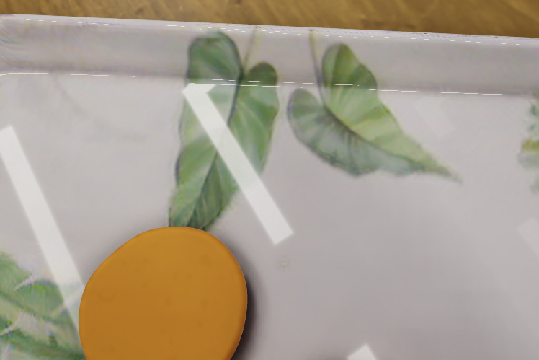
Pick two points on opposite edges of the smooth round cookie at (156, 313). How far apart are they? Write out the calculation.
True span ≈ 4.3 cm
Opposite edges: (78, 313), (246, 313)
Span in the image = 246 - 78 = 168 px
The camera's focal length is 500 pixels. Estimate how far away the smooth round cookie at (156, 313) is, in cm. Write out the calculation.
Distance from the camera = focal length * true span / span in the image = 500 * 4.3 / 168 = 12.8 cm
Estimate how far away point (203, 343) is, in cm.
12.5
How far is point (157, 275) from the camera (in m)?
0.131
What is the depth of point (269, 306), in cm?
13.7
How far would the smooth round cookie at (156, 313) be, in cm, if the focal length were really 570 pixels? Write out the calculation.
Distance from the camera = focal length * true span / span in the image = 570 * 4.3 / 168 = 14.6 cm
